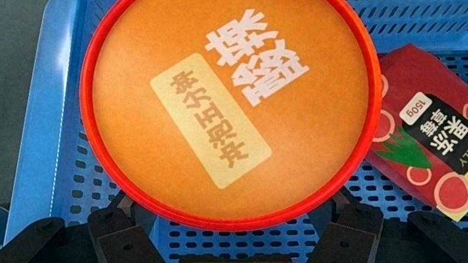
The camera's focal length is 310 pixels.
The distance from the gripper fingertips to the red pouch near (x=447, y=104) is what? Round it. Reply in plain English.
The red pouch near (x=447, y=104) is 17 centimetres away.
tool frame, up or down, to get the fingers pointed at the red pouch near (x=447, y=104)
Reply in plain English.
It's up in the gripper's frame.
